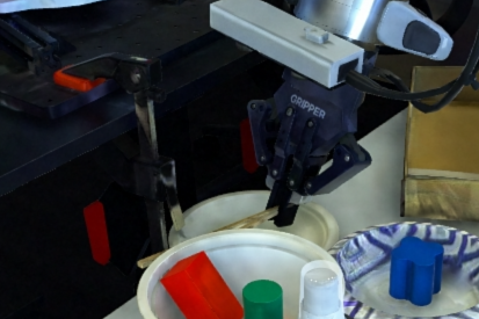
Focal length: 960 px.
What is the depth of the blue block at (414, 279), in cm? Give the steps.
Actual size ≈ 5.4 cm
Edge pixels: (413, 303), (418, 237)
Apparent size = sqrt((418 - 413)^2 + (303 - 237)^2) = 66 px
Depth = focal length * actual size / apparent size = 960 * 5.4 / 66 = 78.5 cm
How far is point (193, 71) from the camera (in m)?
0.841
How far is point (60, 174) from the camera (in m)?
2.591
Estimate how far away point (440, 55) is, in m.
0.778
